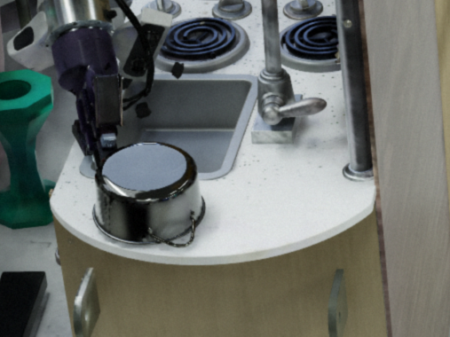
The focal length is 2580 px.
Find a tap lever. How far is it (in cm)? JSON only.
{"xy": [275, 113], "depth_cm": 306.3}
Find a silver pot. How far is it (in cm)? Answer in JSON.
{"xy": [161, 176], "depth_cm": 292.2}
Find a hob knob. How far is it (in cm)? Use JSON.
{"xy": [235, 1], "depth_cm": 339.8}
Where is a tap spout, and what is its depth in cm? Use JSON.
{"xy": [269, 40], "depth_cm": 306.6}
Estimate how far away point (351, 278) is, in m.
3.064
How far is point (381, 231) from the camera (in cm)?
302.2
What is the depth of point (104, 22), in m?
3.079
